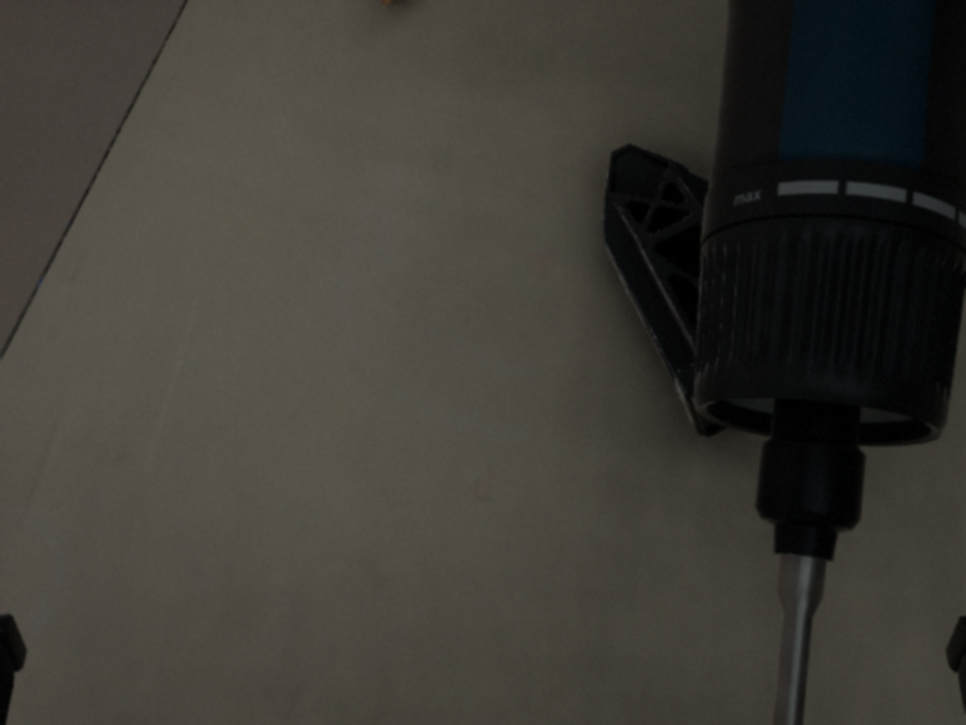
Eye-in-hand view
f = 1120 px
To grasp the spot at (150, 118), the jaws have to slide left.
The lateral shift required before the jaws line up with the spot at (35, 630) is 0.12 meters to the left.
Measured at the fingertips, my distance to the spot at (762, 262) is 0.08 meters.
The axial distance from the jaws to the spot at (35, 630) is 0.13 meters.
